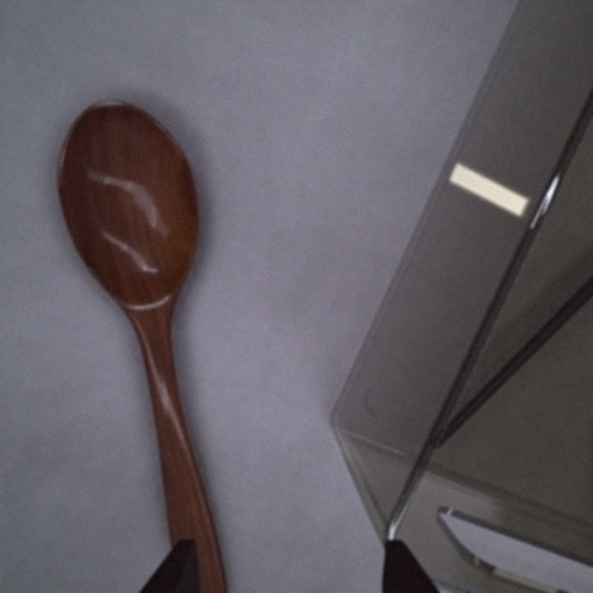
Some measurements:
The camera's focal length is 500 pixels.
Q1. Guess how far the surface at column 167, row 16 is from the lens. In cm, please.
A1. 17 cm

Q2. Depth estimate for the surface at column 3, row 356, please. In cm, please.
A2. 17 cm

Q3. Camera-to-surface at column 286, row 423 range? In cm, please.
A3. 19 cm

